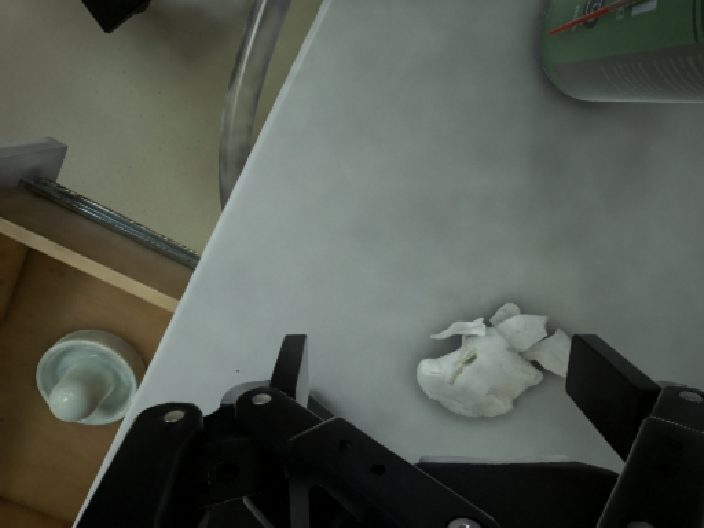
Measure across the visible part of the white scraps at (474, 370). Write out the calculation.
True size ≈ 8.2 cm
Edges: (429, 396), (545, 331)
Size in pixels = √((545 - 429)² + (396 - 331)²) = 133 px
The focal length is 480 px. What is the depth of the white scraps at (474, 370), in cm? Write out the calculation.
Depth = focal length · true size / size in pixels = 480 · 8.2 / 133 = 29.6 cm
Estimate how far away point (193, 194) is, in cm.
114.4
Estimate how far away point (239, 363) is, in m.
0.312
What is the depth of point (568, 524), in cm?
7.7
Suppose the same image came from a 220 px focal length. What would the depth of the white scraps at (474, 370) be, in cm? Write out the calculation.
Depth = focal length · true size / size in pixels = 220 · 8.2 / 133 = 13.6 cm
